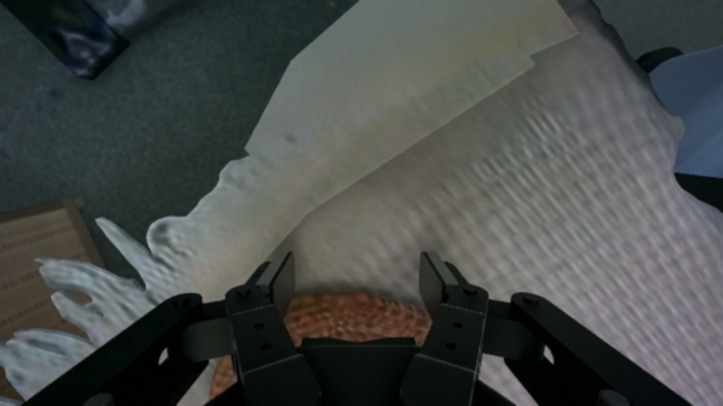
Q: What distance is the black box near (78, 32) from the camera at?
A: about 0.765 metres
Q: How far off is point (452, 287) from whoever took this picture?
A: about 0.115 metres
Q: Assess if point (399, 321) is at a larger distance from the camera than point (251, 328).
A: yep
